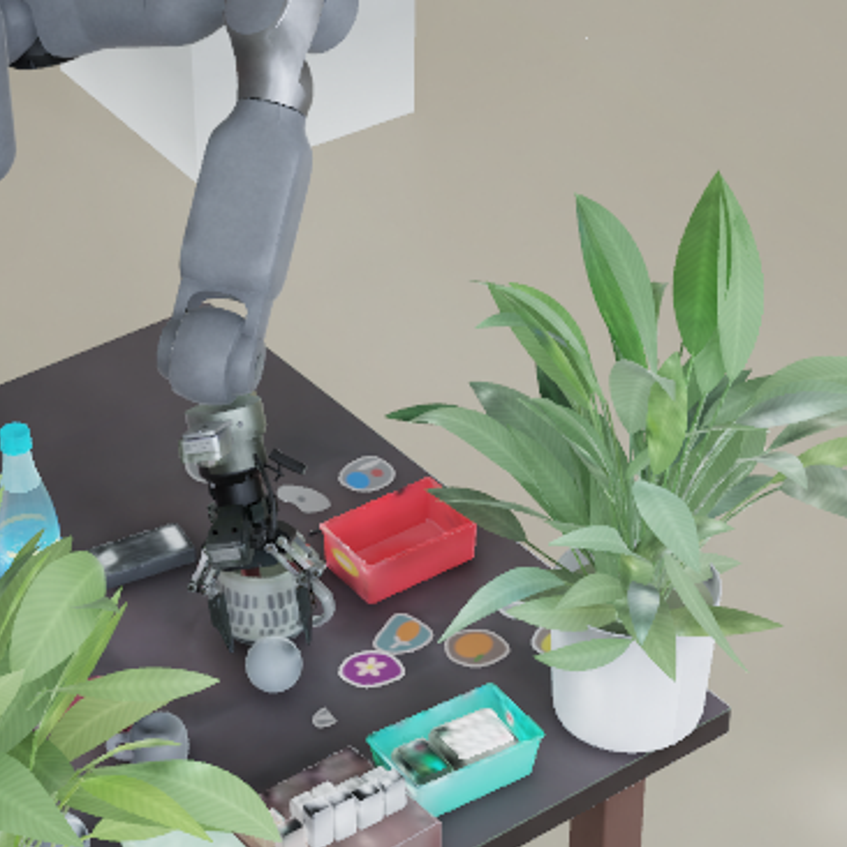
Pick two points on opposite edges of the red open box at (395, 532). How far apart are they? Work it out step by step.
True span ≈ 10.5 cm
Endpoints: (379, 497), (418, 583)
Span in the image = √((418 - 379)² + (583 - 497)²) = 94 px
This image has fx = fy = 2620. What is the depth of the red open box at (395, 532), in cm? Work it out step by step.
Distance = focal length · true span / span in the image = 2620 · 10.5 / 94 = 292.7 cm
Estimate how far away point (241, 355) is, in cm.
249.0
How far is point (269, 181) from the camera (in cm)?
249.7
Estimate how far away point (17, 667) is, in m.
1.981
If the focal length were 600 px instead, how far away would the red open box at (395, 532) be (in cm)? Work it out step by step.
Distance = focal length · true span / span in the image = 600 · 10.5 / 94 = 67.0 cm
